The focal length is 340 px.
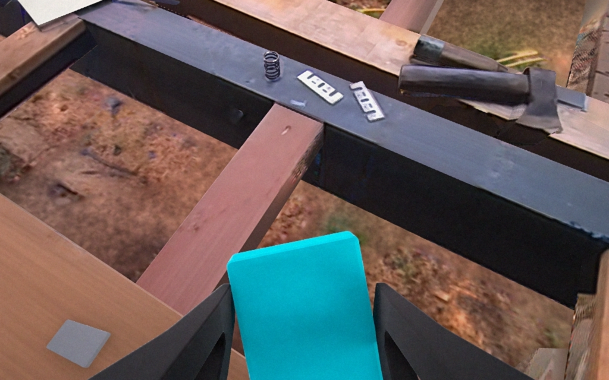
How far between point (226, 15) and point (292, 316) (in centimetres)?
80.5

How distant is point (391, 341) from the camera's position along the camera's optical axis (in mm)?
99

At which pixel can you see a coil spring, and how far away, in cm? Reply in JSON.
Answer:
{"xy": [268, 62], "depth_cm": 54.0}

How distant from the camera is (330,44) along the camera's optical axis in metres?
0.688

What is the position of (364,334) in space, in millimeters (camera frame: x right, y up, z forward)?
(19, -46, 109)

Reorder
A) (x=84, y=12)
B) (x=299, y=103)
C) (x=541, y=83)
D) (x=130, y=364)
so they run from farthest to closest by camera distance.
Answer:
(x=84, y=12) → (x=541, y=83) → (x=299, y=103) → (x=130, y=364)

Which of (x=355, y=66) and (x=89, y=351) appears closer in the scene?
(x=89, y=351)

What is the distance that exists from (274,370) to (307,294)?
2.6cm

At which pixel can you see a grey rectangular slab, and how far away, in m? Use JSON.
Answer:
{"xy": [81, 348], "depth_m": 0.348}

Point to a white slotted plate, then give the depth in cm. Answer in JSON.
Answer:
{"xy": [313, 80], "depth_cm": 56.7}

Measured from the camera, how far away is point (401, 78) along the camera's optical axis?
0.618 m

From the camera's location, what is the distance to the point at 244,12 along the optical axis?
737 mm

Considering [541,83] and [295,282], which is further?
[541,83]

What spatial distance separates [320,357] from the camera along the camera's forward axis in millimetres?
108

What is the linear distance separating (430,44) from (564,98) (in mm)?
252

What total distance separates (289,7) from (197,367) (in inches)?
31.45

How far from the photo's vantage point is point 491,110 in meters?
0.607

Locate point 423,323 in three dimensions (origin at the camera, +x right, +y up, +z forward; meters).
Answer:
(0.027, -0.030, 0.078)

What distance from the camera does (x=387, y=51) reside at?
26.75 inches

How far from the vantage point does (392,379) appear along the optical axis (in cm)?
9.3
